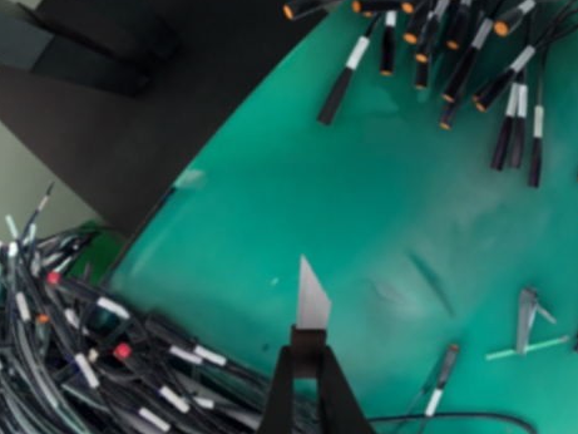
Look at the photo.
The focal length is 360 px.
The distance from the camera to the spot at pixel 94,354 is 0.18 m.
The distance from the camera to the spot at pixel 441,368 is 0.23 m.
From the viewpoint of this photo, the spot at pixel 28,277 is 0.18 m away.
From the spot at pixel 28,277 to the spot at pixel 441,368 it is 0.28 m.
The spot at pixel 551,340 lies at roughly 0.24 m from the camera.
The camera sees the spot at pixel 98,370 at a depth of 0.19 m.
The distance between the camera and the spot at pixel 35,403 comes out to 0.19 m.
Along the camera's viewing axis, the spot at pixel 16,75 is 0.59 m out.
